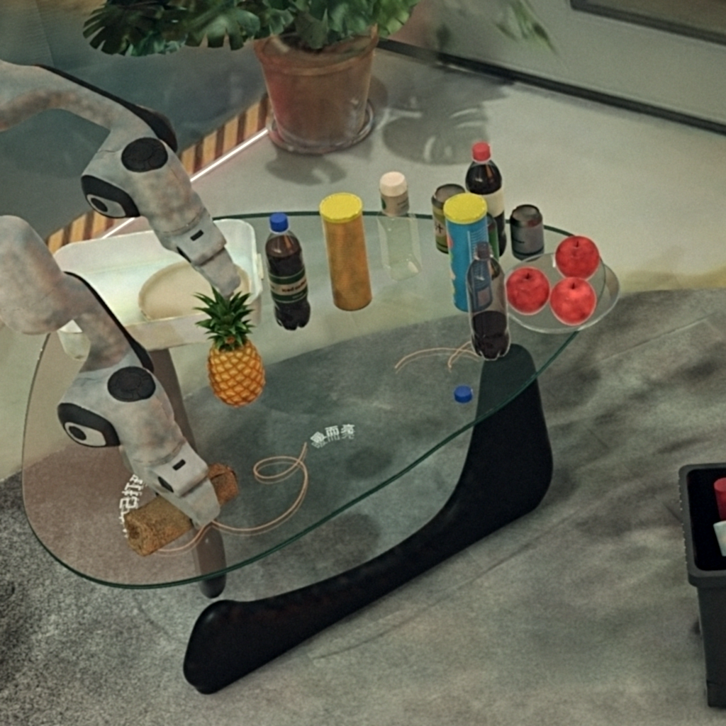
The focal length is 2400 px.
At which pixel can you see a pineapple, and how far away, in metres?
[231, 386], 3.883 metres

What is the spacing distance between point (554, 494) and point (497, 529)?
5.54 inches

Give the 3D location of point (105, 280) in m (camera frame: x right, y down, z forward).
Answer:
(-0.453, -0.145, 4.220)

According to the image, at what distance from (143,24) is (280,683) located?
1340mm

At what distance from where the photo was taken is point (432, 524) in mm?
4116

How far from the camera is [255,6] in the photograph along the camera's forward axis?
181.99 inches

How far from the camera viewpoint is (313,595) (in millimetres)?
4009

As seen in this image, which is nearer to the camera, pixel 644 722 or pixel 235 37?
pixel 644 722

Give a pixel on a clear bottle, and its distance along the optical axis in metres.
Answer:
(495, 301), 3.871 metres

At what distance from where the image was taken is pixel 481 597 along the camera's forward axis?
409.2 cm

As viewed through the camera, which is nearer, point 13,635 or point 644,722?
point 644,722

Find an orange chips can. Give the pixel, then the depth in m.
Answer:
[338, 244], 4.001 m

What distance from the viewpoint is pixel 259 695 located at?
3967mm

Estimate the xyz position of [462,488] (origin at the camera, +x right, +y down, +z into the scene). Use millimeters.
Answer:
(170, 214, 4111)

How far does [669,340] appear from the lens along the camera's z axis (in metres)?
4.564

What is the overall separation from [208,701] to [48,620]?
35.6 centimetres

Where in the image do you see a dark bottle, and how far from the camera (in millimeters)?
(278, 270), 3972 millimeters

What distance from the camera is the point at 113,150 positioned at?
365.1 cm

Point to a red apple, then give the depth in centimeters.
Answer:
(576,256), 403.4 centimeters

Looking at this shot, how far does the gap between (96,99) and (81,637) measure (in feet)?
3.190

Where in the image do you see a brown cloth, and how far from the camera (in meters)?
(162, 519), 3.686 meters

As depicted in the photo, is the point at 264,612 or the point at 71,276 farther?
the point at 264,612

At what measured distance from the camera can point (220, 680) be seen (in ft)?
12.997
